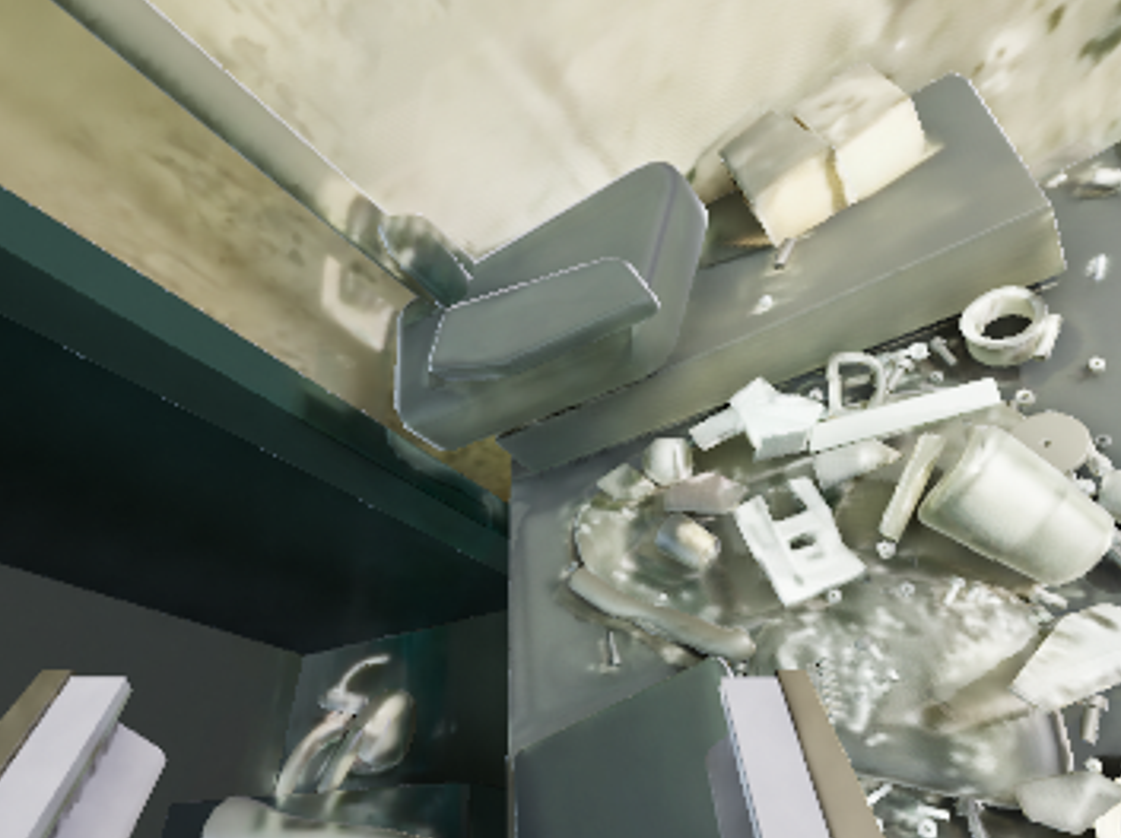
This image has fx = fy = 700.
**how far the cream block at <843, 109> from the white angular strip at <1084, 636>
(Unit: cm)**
The segment joining the cream block at <843, 109> and the white angular strip at <1084, 636> has a length of 20.7 cm.

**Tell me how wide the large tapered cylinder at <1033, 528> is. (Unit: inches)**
To fit around the large tapered cylinder at <1033, 528>, the fingers should spread 1.2 in.

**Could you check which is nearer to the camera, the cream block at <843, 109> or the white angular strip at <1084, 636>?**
When the cream block at <843, 109> and the white angular strip at <1084, 636> are compared by distance to the camera, the closer is the white angular strip.

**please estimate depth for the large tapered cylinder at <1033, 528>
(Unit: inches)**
The camera sees the large tapered cylinder at <1033, 528> at a depth of 7.5 in.

